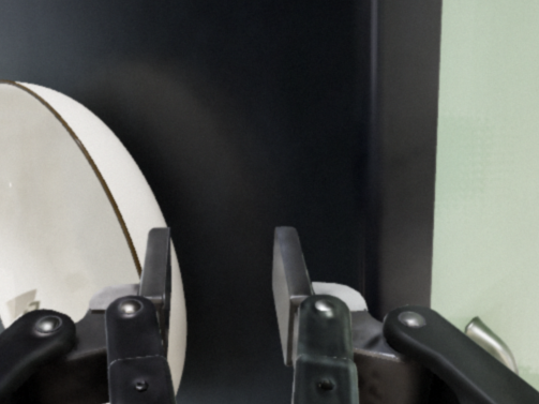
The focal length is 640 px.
The gap between the jaw tips and the surface at (48, 215) is about 22.0 centimetres.
From the end effector fingertips to the surface at (442, 232) it is 11.3 centimetres.
